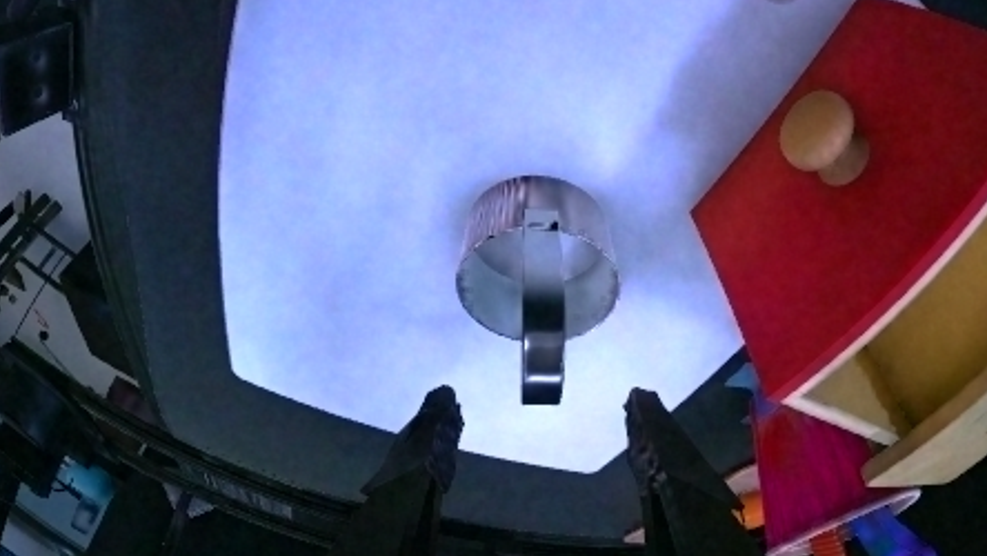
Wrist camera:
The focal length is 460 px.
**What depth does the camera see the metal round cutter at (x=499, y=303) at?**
18.2 cm

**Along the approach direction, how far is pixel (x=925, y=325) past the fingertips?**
2.3 cm

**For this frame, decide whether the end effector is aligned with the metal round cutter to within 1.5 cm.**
No

